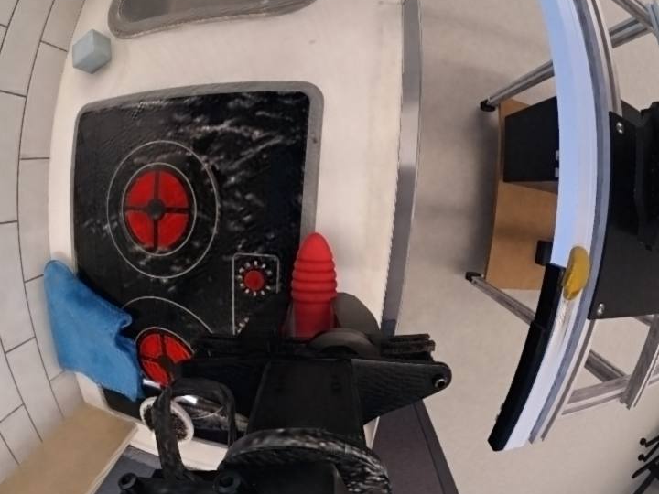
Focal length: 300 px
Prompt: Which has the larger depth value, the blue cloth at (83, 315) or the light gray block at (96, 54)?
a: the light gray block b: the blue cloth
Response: b

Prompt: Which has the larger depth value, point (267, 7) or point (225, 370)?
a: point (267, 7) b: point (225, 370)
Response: a

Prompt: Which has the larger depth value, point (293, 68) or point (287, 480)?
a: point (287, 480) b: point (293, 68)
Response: b

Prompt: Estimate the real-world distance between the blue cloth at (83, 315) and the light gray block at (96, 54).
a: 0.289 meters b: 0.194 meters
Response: b

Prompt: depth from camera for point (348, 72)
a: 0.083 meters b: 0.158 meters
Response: b

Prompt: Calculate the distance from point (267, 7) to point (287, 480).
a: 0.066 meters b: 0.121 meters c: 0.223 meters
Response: c

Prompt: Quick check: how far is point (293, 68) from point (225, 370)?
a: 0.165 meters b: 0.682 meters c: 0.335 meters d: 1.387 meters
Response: a

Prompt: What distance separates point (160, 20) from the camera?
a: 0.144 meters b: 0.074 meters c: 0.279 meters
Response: a

